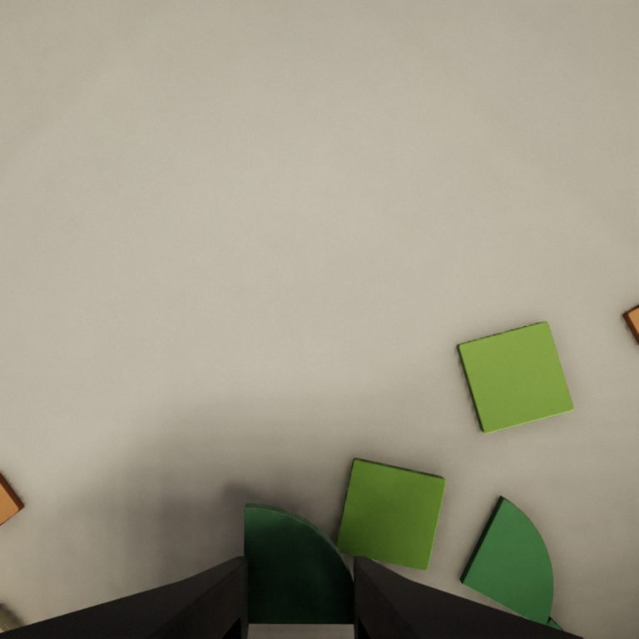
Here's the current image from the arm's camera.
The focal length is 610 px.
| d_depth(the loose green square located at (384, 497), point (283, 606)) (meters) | 0.035 |
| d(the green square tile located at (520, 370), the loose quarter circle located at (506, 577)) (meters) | 0.057 |
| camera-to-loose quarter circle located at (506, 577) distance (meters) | 0.168 |
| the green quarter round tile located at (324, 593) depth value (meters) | 0.134 |
